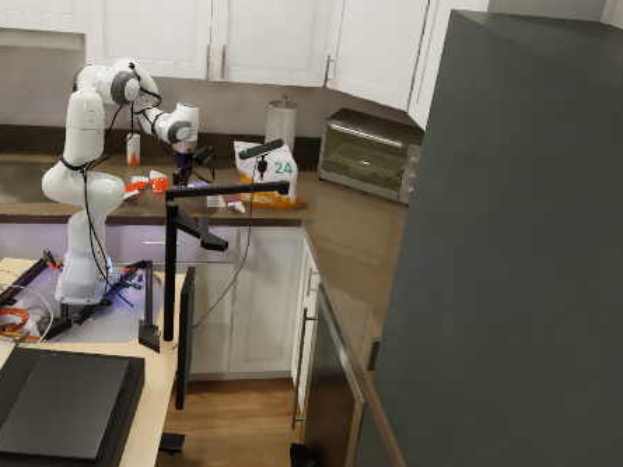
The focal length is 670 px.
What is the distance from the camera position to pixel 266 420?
9.640 ft

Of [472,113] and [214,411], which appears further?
[214,411]

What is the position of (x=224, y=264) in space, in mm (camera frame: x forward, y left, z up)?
(2715, 353, -128)

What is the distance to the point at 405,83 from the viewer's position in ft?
8.32

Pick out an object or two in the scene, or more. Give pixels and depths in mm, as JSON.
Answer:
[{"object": "laptop", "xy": [86, 399], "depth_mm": 1637}]

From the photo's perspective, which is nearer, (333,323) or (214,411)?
(333,323)

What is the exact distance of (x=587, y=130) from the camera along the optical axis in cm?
95.1

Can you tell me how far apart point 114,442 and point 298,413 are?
1.54 metres

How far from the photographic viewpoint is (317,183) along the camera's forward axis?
2.98 metres

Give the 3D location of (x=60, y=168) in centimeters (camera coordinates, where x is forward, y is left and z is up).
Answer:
(200.1, 75.6, 19.6)

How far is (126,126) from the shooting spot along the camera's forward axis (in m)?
2.98

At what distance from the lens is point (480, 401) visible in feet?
4.09

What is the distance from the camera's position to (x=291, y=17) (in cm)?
259.5

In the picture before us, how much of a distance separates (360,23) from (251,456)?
5.862 feet

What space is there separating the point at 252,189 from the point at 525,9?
35.58 inches

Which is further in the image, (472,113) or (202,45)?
(202,45)

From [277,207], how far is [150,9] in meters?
0.90

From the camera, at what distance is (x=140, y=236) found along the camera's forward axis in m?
2.58
